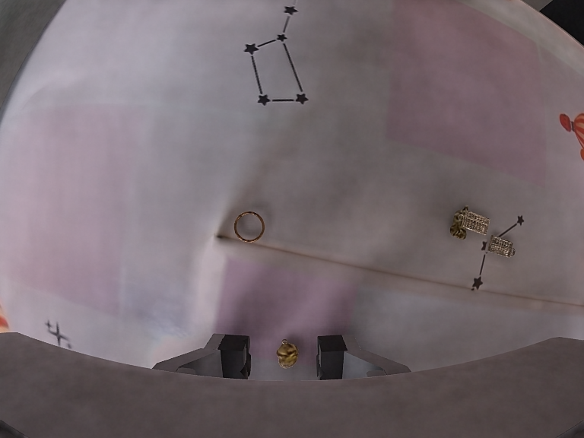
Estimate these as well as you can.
- I need to know whether point [490, 55] is less than 8.1 cm from the hand's fingertips. Format: JSON
- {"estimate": false}
- I need to know whether point [357, 119] is less than 20 cm from the hand's fingertips. Format: JSON
- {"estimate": true}
- I need to know whether point [403, 128] is less than 20 cm from the hand's fingertips. Format: JSON
- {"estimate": true}
